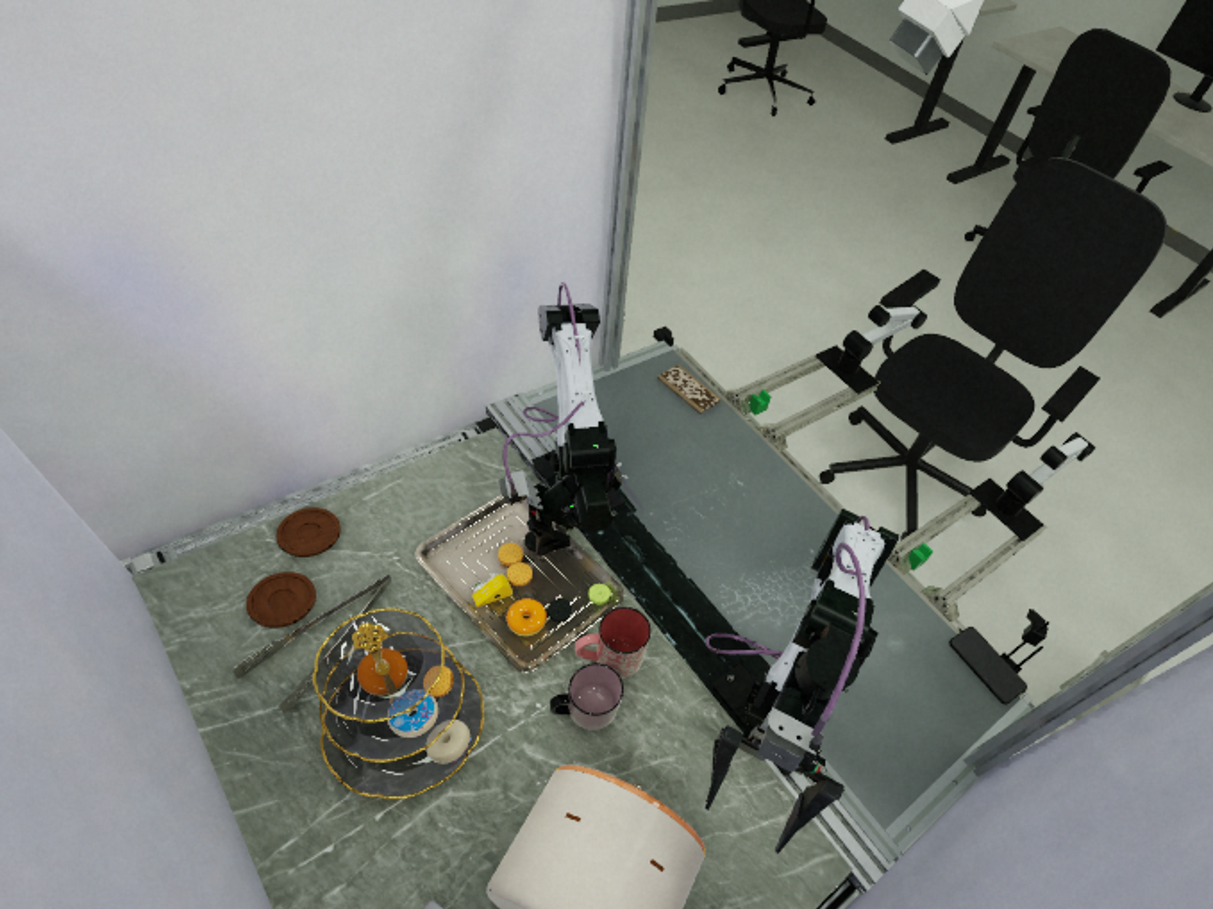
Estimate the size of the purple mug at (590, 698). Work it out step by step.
Real size ≈ 10.5 cm
Edge pixels: (572, 719), (616, 672)
Size in pixels = √((616 − 572)² + (719 − 672)²) = 64 px
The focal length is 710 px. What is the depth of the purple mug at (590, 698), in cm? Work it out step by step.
Depth = focal length × real size ÷ size in pixels = 710 × 10.5 ÷ 64 = 116.5 cm
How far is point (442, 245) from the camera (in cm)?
124.4
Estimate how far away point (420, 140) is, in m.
1.093
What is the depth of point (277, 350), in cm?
119.1
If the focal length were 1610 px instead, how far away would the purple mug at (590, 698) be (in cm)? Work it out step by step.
Depth = focal length × real size ÷ size in pixels = 1610 × 10.5 ÷ 64 = 264.1 cm
